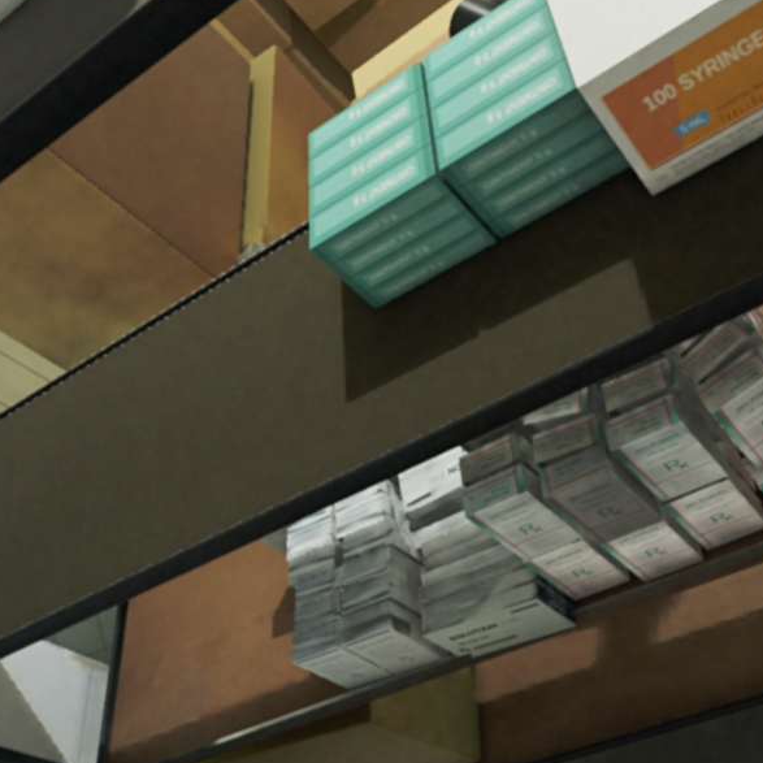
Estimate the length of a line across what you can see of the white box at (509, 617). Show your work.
Physical size ≈ 14.9 cm
Edges: (433, 641), (563, 601)
Size in the image = √((563 - 433)² + (641 - 601)²) = 136 px
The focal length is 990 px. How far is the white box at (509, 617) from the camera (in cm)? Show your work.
Distance = focal length × physical size / size in the image = 990 × 14.9 / 136 = 108.5 cm
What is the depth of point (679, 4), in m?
0.651
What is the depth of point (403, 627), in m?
1.052
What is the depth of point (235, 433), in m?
0.912
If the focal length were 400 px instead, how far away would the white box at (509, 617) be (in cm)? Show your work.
Distance = focal length × physical size / size in the image = 400 × 14.9 / 136 = 43.8 cm
